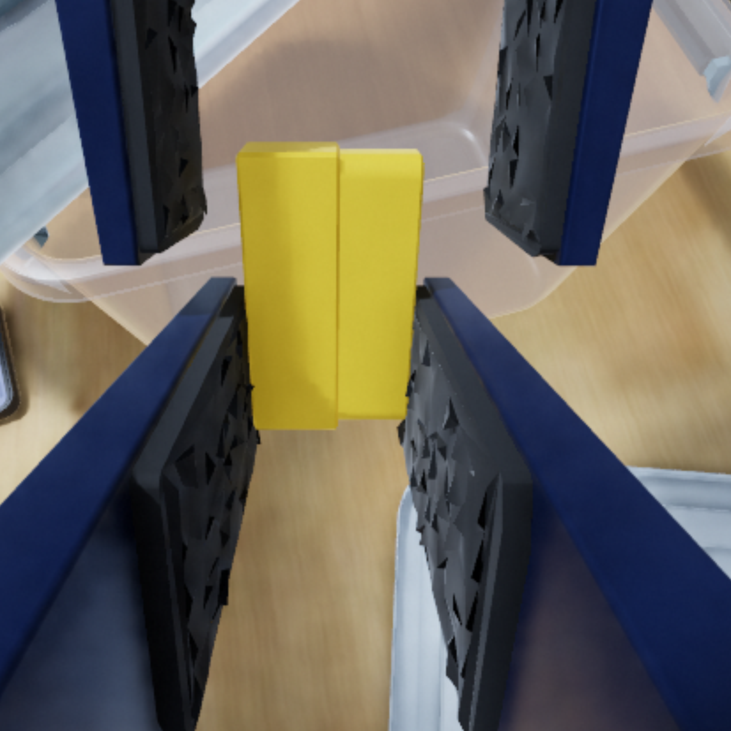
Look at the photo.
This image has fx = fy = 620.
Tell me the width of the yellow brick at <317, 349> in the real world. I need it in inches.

0.8

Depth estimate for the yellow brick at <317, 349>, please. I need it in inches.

3.2

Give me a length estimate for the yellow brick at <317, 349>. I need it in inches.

1.5

